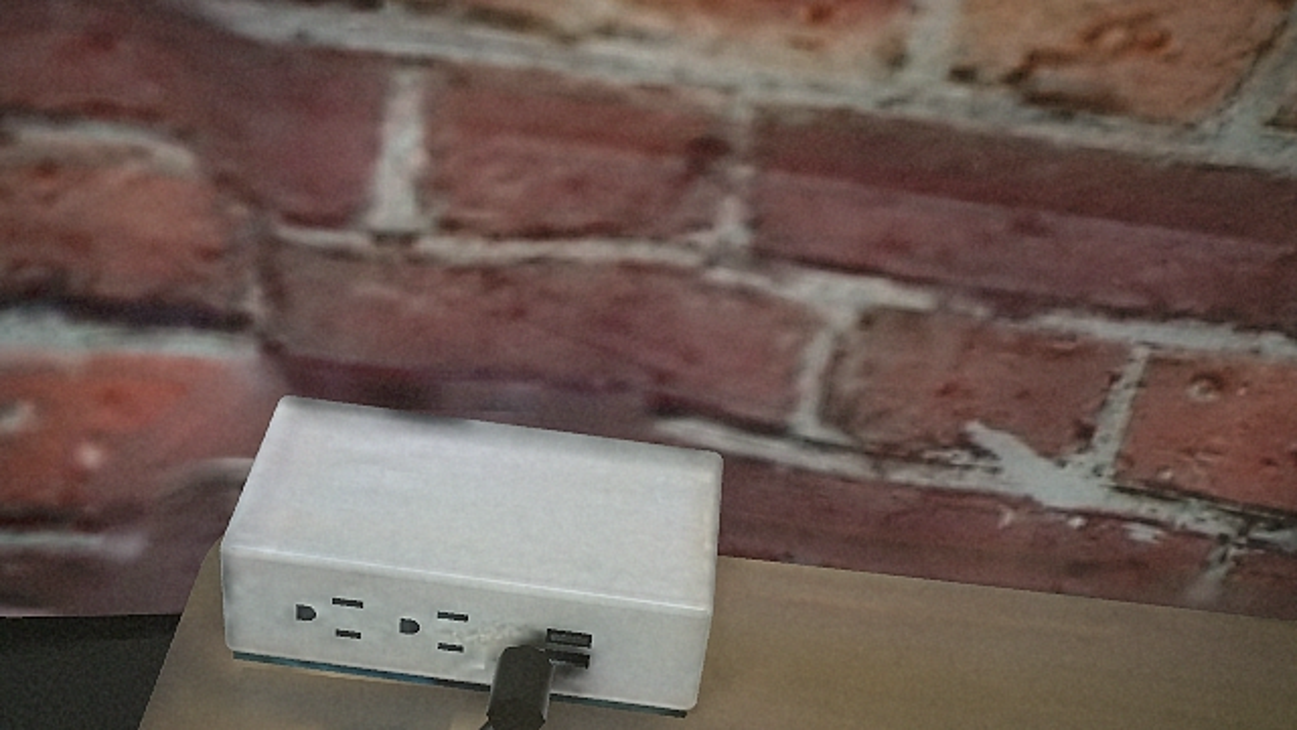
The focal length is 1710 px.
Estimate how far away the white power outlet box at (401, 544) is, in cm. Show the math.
Real size ≈ 13.9 cm
Opposite edges: (229, 522), (715, 586)
Apparent size = sqrt((715 - 229)^2 + (586 - 522)^2) = 490 px
Depth = focal length * real size / apparent size = 1710 * 13.9 / 490 = 48.5 cm
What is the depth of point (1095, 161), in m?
0.483
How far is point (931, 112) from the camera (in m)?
0.472
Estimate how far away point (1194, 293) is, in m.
0.514
